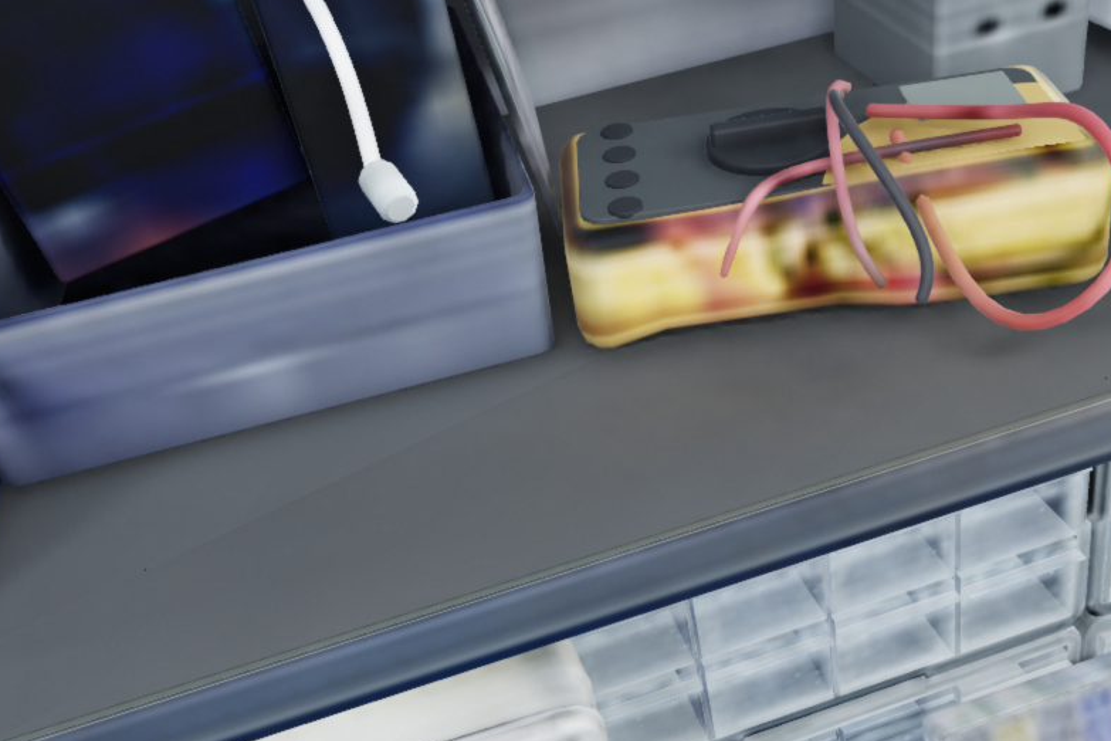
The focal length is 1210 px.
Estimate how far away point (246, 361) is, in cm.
38.6
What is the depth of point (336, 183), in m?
0.404
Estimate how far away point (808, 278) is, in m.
0.391
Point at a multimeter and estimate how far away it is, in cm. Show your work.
Pixel: (825, 198)
Edges: (840, 79), (858, 303)
Size in pixels = √((858 − 840)² + (303 − 79)²) = 225 px
True size ≈ 7.5 cm
Distance = focal length × true size ÷ size in pixels = 1210 × 7.5 ÷ 225 = 40.3 cm
